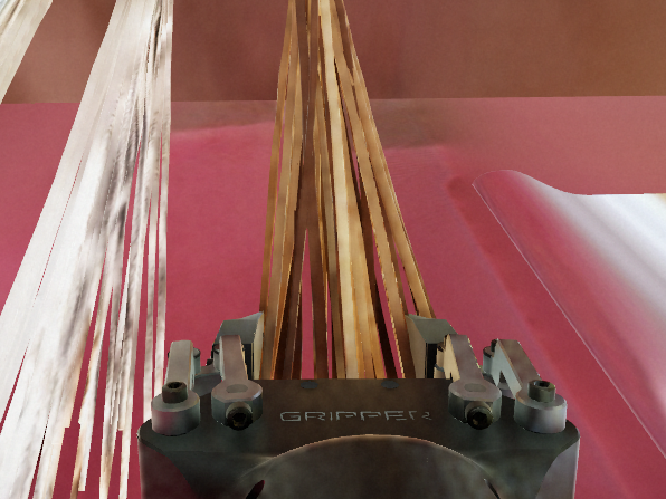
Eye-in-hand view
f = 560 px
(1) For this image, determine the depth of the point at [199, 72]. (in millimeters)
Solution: approximately 552 mm
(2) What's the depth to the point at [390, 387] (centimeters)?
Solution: approximately 13.8 cm
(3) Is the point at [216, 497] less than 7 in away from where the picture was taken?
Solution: yes
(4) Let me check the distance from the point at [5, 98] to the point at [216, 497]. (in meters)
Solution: approximately 0.578 m
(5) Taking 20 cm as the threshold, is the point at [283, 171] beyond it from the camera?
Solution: yes
